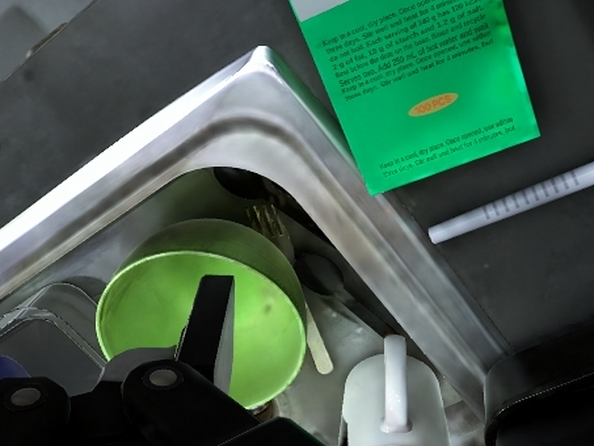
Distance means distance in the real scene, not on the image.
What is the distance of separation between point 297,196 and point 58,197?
0.128 metres

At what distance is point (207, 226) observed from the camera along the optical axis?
1.586 feet

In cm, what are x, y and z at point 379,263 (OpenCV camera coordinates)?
(4.5, 2.2, 39.7)

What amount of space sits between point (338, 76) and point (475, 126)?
0.066 m

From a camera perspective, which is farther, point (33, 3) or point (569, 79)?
point (33, 3)

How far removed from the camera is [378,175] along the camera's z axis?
34.4 centimetres

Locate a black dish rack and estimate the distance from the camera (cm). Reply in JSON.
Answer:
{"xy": [514, 381], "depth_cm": 38.8}

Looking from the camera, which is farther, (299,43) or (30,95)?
(30,95)

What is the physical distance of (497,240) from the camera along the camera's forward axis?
0.386 meters

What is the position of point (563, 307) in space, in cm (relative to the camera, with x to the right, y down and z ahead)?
(14.6, 4.7, 40.4)

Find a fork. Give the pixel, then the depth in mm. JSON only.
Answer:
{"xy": [281, 244], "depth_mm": 546}

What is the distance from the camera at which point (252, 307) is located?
0.570 m

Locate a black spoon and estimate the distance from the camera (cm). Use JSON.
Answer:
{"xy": [321, 277], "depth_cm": 55.7}

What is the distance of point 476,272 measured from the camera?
39.7cm

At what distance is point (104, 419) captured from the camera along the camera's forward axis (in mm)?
107

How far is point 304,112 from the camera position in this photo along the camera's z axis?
13.83 inches

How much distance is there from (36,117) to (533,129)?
0.796ft

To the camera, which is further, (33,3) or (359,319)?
(33,3)

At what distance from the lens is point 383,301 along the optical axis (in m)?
0.410

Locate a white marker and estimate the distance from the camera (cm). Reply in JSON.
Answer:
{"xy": [560, 184], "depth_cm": 35.4}

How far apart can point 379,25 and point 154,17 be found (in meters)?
0.106
